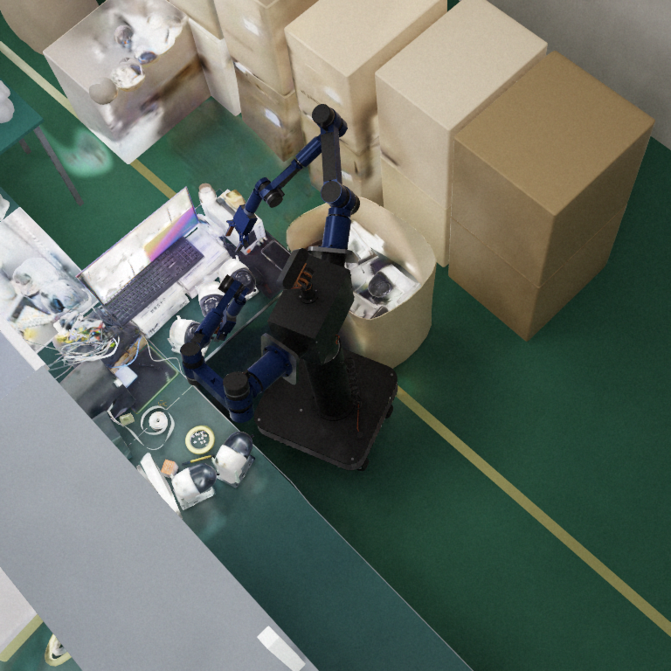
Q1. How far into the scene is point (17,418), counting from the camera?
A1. roughly 11.3 feet

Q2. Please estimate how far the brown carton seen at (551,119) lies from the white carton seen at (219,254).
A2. roughly 4.8 feet

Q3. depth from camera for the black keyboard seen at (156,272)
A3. roughly 13.6 feet

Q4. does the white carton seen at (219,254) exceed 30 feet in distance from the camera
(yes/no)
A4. no

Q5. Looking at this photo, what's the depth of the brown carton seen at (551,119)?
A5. roughly 12.9 feet

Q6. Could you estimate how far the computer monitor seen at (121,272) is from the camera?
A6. roughly 13.3 feet

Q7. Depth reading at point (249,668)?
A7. roughly 10.0 feet

